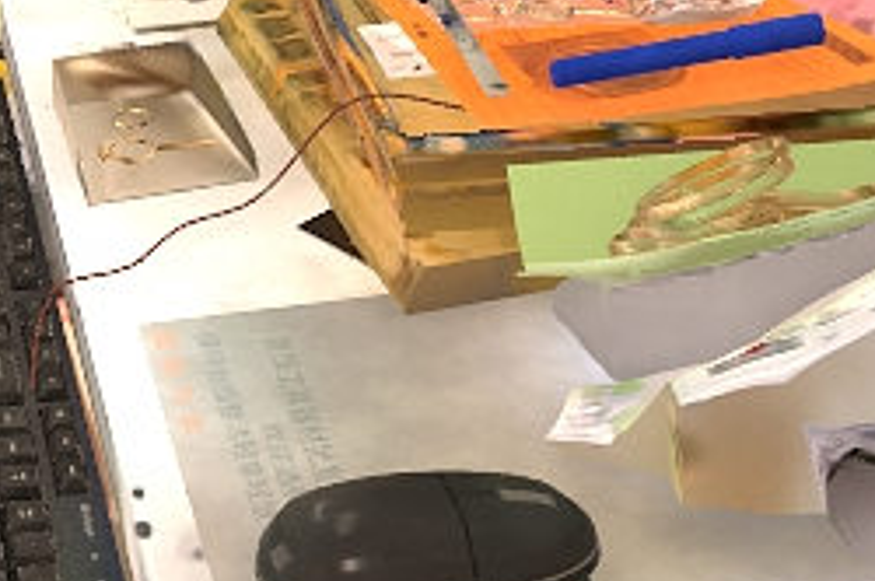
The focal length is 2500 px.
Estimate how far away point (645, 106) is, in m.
0.967
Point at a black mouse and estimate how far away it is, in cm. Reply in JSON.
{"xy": [404, 540], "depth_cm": 78.3}
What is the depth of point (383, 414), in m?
0.894
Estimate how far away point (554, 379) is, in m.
0.910
